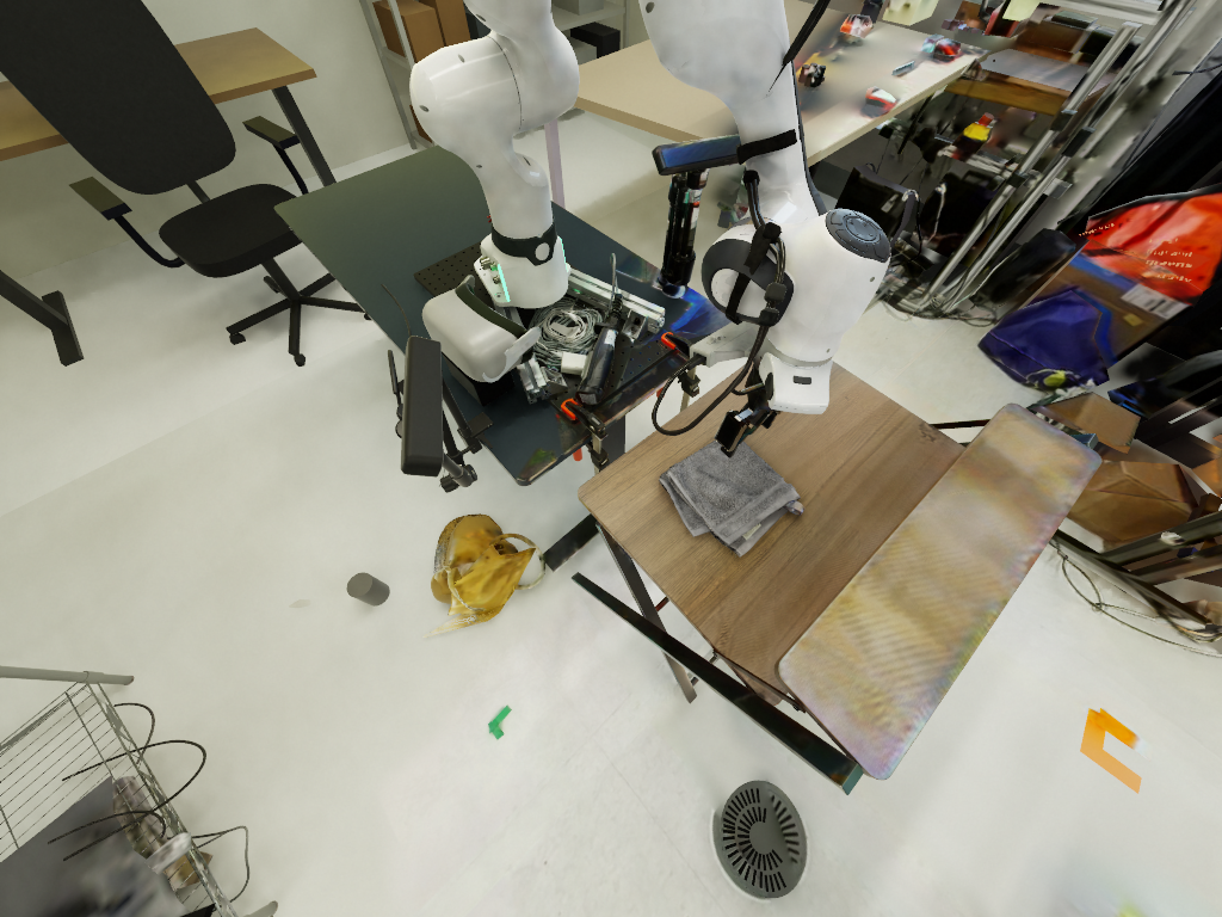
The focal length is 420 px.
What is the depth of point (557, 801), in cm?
109.5
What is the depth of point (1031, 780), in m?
1.115
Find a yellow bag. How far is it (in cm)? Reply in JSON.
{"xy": [477, 552], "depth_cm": 130.8}
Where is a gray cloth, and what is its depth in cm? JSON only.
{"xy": [746, 515], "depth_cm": 71.6}
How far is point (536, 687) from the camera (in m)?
1.230
